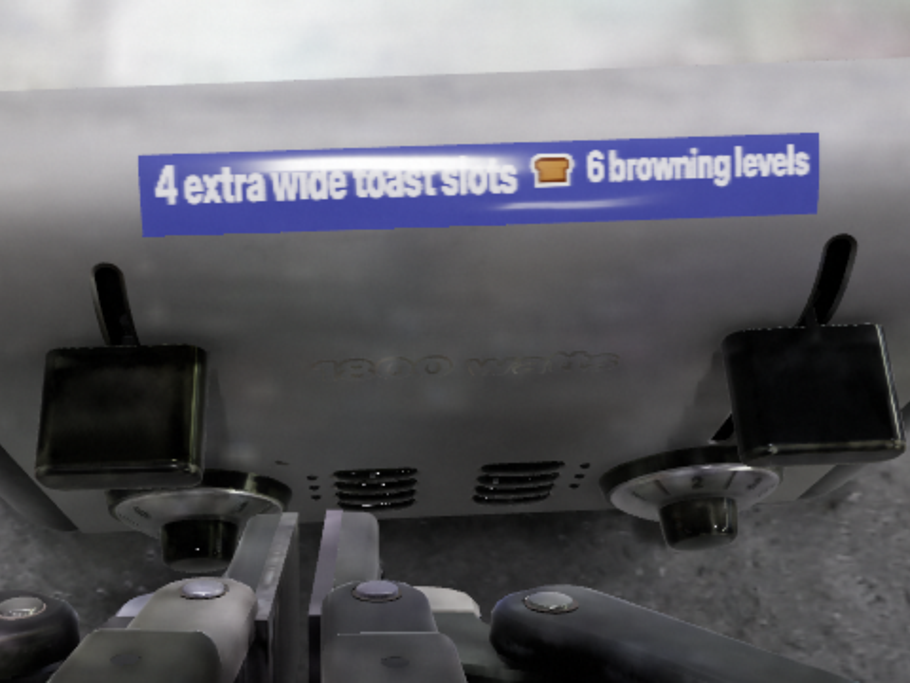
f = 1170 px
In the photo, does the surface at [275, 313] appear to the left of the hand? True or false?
true

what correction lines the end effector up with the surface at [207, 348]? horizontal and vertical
1.0 in left, 1.1 in up

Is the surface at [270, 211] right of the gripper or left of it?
left

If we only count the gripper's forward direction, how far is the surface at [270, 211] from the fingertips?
around 2.0 in

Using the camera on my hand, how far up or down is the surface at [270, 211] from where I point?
2.1 in up

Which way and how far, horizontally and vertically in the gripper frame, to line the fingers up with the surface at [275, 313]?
0.4 in left, 1.4 in up

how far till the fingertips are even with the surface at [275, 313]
around 2.3 in

